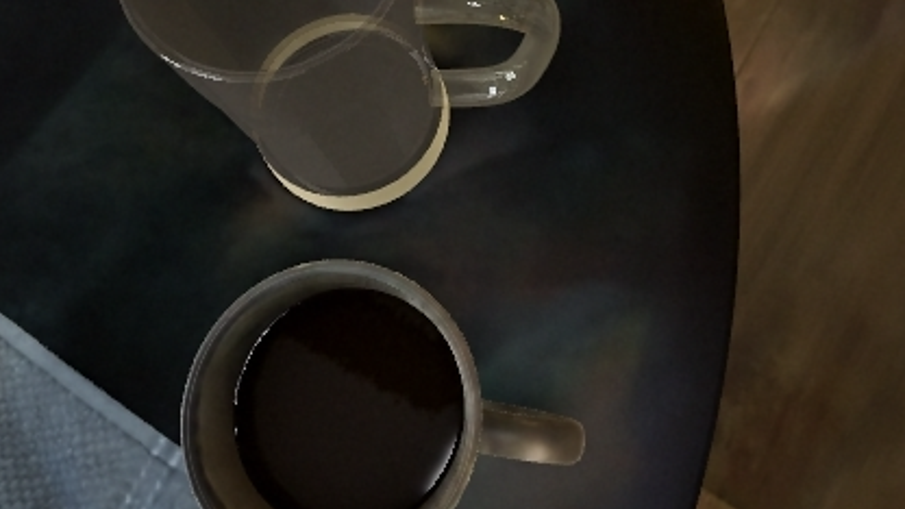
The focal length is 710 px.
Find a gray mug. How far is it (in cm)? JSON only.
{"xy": [340, 420], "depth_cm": 23.3}
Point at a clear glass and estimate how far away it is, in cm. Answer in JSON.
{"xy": [346, 61], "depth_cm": 19.6}
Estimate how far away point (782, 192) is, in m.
1.075
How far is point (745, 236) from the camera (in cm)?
105.9
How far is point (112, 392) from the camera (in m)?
0.313
